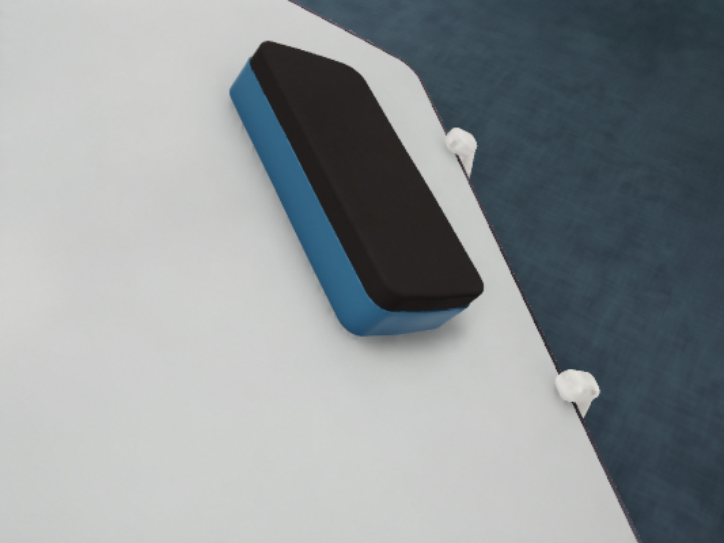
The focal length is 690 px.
In this picture, how far from the camera is the point at column 550, row 6?
(A) 795 millimetres
(B) 490 millimetres
(C) 1290 millimetres
(B)

Which of the point at column 129, row 517 and the point at column 395, row 540 is at the greater distance from the camera?
(A) the point at column 129, row 517
(B) the point at column 395, row 540
(B)

What's the distance between the point at column 110, row 186 and the point at column 208, row 376?
(A) 61 millimetres
(B) 242 millimetres
(C) 121 millimetres
(D) 30 millimetres
(A)

